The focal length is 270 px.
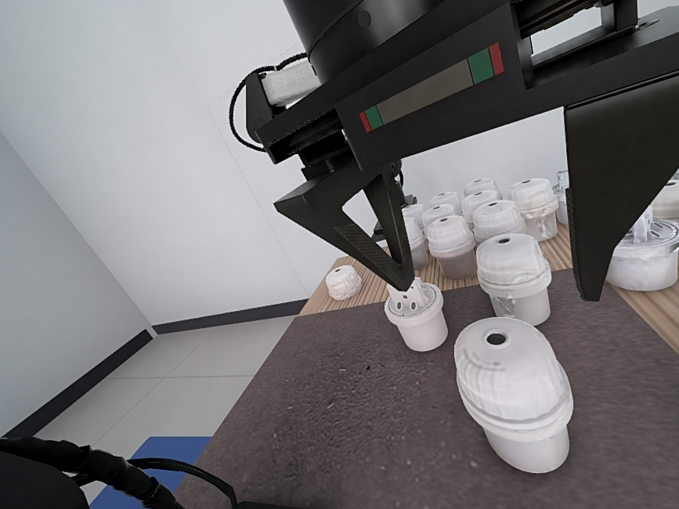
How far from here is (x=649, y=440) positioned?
4.75 inches

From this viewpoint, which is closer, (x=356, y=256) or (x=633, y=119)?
(x=633, y=119)

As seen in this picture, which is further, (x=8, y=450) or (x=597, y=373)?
(x=597, y=373)

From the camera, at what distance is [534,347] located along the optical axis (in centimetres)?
11.5

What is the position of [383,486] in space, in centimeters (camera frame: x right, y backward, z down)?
(2.6, -15.8, 12.8)

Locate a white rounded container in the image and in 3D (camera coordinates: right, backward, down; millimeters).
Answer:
[538,446], at (90, -121, 86)

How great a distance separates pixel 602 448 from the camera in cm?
12.6

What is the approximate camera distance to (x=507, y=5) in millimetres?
41

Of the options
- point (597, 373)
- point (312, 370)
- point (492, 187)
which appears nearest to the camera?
point (597, 373)

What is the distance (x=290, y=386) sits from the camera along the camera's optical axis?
26.3 centimetres

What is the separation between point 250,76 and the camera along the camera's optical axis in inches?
19.79

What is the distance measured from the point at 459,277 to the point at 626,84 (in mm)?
271

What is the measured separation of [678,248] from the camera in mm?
161

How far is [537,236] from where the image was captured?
0.936 feet

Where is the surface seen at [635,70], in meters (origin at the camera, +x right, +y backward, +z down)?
(0.047, -0.037, -0.029)

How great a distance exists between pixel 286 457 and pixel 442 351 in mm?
136

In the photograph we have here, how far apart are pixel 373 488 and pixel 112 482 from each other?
122 millimetres

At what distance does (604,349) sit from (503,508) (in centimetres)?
11.2
